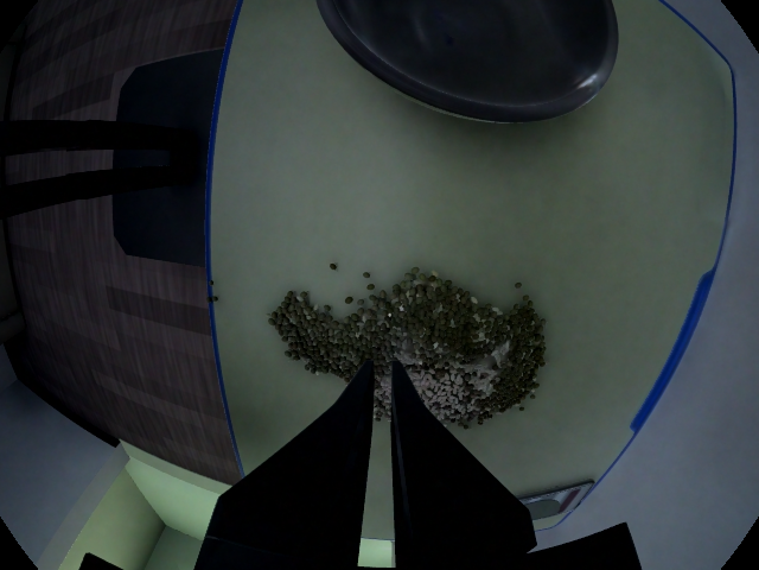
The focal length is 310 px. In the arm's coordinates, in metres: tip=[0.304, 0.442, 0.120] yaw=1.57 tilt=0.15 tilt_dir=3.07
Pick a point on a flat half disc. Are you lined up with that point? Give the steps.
Flat half disc: at (539, 510)
Spot straight below the gripper: (385, 292)
Gap right in the picture ≈ 0.193 m
Gap up in the picture ≈ -0.288 m
Picture right, in the arm's axes = (cos(yaw), sin(yaw)) = (cos(1.57), sin(1.57)) = (0.001, 1.000)
Picture up, in the arm's axes = (-sin(yaw), cos(yaw)) = (-1.000, 0.001)
Move = gap right × picture right + gap up × picture up = 0.193 × (0.001, 1.000) + (-0.288) × (-1.000, 0.001) = (0.288, 0.193) m
New position = tip + move = (0.304, 0.442) + (0.288, 0.193) = (0.592, 0.635) m
Distance to move = √(0.288² + 0.193²) = 0.347 m
Lined up (within 0.02 m)? 0.347 ≥ 0.02, so no
